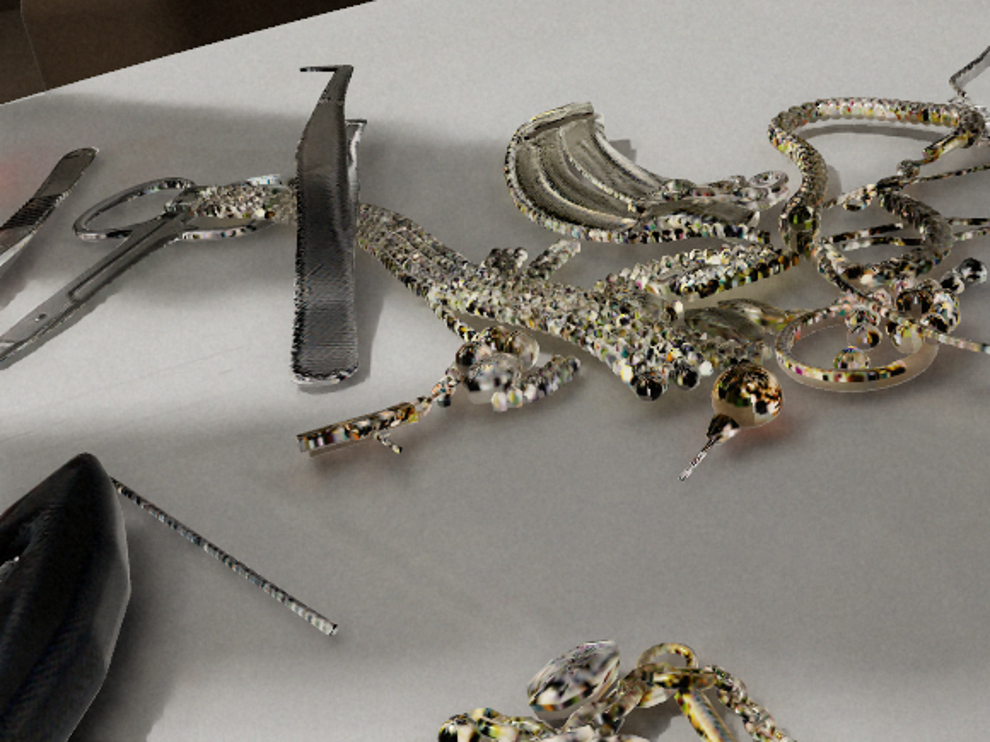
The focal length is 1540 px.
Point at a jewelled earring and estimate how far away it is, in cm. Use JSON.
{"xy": [516, 352], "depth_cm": 20.7}
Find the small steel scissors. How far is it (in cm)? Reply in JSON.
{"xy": [41, 314], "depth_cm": 25.6}
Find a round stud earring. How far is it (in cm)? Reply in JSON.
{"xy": [738, 391], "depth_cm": 18.3}
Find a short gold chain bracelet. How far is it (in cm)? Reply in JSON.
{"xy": [572, 686], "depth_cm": 14.3}
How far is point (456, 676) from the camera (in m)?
0.15
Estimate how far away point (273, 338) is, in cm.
23.7
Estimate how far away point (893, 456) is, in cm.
17.7
